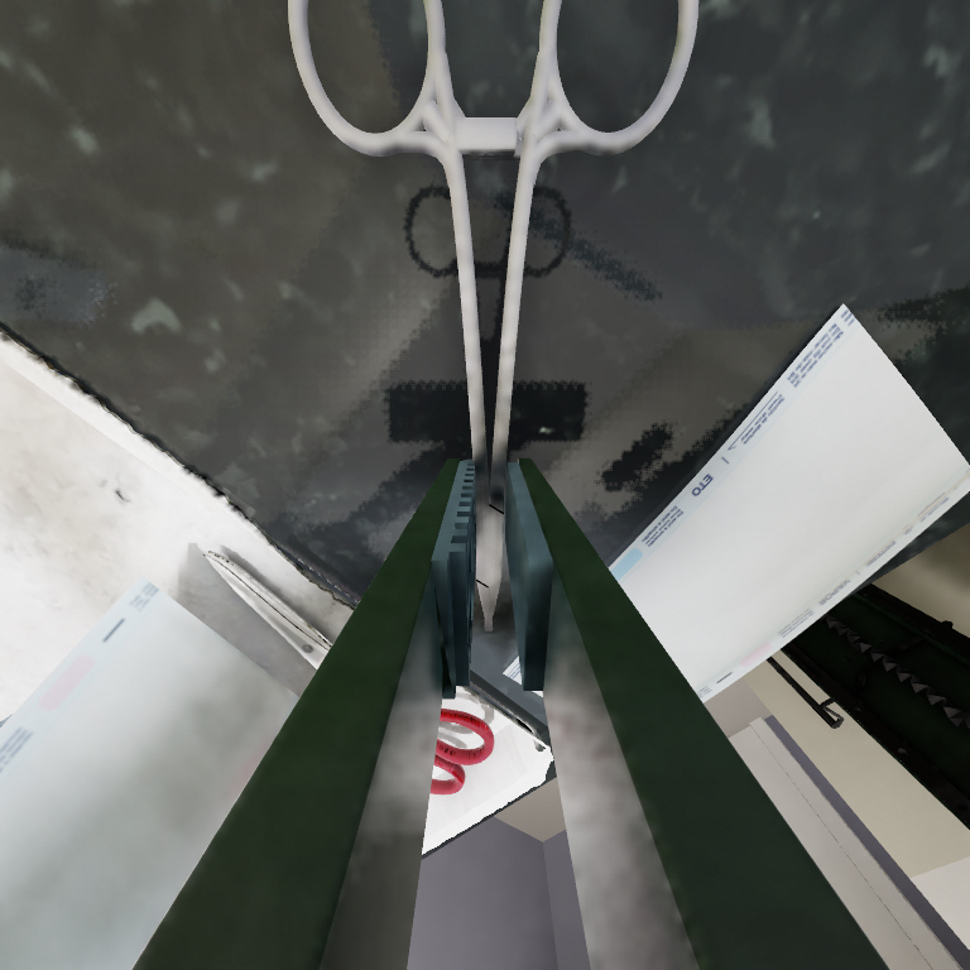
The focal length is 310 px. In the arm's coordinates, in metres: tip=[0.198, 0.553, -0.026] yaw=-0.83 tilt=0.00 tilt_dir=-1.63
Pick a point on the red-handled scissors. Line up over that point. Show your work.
Red-handled scissors: pixel (244, 584)
Spot straight below the gripper: (488, 462)
Offset right in the picture ≈ -0.120 m
Offset up in the picture ≈ -0.065 m
Picture right, in the arm's axes = (cos(yaw), sin(yaw)) = (cos(-0.83), sin(-0.83)) = (0.675, -0.738)
Picture up, in the arm's axes = (-sin(yaw), cos(yaw)) = (0.738, 0.675)
Move = offset right × picture right + offset up × picture up = -0.120 × (0.675, -0.738) + (-0.065) × (0.738, 0.675) = (-0.129, 0.045) m
New position = tip + move = (0.198, 0.553) + (-0.129, 0.045) = (0.069, 0.598) m
Length of the move = √((-0.129)² + 0.045²) = 0.137 m
Lined up to begin with (within 0.02 m)? 0.137 ≥ 0.02, so no
